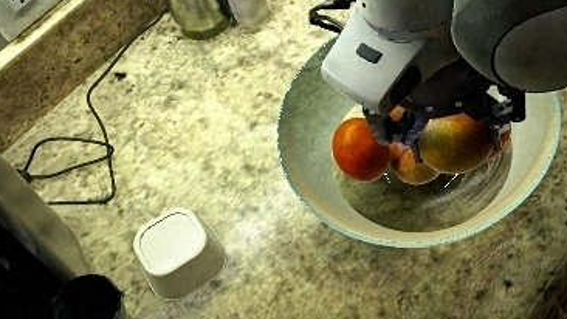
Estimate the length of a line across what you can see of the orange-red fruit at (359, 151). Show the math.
Actual size ~ 6.8 cm
Edges: (338, 127), (380, 176)
Size in the image = sqrt((380 - 338)**2 + (176 - 127)**2) = 65 px
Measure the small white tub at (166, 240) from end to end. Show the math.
Actual size ~ 8.5 cm
Edges: (144, 275), (213, 230)
Size in the image = sqrt((213 - 144)**2 + (275 - 230)**2) = 82 px
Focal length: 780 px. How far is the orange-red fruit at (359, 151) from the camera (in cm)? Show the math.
Depth = focal length * actual size / size in the image = 780 * 6.8 / 65 = 81.6 cm
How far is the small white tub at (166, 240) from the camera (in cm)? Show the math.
Depth = focal length * actual size / size in the image = 780 * 8.5 / 82 = 80.9 cm
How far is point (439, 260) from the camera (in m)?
0.824
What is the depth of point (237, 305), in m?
0.815
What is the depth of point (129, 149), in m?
0.940
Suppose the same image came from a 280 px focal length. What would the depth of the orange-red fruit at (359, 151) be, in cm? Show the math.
Depth = focal length * actual size / size in the image = 280 * 6.8 / 65 = 29.3 cm
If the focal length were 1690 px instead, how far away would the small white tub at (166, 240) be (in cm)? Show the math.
Depth = focal length * actual size / size in the image = 1690 * 8.5 / 82 = 175.2 cm
